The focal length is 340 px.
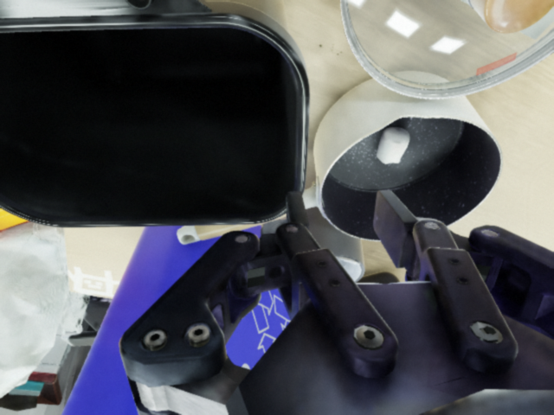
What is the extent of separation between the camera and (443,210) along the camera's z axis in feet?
1.213

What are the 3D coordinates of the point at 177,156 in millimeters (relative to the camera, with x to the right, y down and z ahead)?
(-76, -39, 258)

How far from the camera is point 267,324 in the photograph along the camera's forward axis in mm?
376

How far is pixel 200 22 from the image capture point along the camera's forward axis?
0.422 feet

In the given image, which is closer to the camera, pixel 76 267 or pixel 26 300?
pixel 76 267

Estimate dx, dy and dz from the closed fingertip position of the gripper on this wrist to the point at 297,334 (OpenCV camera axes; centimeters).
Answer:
(-2.6, 3.0, -9.0)

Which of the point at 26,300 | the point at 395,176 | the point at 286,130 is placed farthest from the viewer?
the point at 26,300

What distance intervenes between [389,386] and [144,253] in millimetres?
379

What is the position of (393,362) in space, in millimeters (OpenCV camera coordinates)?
(24, 32, 69)

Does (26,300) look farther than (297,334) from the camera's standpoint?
Yes

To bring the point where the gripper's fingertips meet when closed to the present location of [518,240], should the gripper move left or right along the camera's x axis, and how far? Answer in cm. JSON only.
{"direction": "right", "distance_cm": 5.0}

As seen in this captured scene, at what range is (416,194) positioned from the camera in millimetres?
403

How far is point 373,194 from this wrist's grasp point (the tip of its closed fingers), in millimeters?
269

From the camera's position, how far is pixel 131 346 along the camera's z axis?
76mm

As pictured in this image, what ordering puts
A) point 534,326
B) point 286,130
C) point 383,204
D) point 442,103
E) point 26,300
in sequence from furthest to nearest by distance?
point 26,300 > point 442,103 > point 286,130 > point 383,204 > point 534,326

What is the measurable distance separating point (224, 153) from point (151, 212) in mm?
71

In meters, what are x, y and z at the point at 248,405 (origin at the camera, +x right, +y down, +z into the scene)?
(-0.006, 0.038, 0.065)

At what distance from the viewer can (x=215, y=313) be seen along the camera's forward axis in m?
0.103

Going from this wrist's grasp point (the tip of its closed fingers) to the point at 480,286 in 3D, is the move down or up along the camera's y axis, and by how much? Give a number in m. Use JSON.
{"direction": "down", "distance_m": 0.020}

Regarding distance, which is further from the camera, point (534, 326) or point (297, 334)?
point (534, 326)

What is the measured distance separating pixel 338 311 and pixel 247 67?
0.277 m

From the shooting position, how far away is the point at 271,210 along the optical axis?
218 millimetres

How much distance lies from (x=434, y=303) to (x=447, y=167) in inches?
13.35

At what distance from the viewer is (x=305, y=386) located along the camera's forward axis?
6.8 centimetres

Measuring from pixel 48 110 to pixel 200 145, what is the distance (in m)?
0.111

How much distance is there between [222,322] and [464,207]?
325 mm

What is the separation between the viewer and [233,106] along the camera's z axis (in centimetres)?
29.8
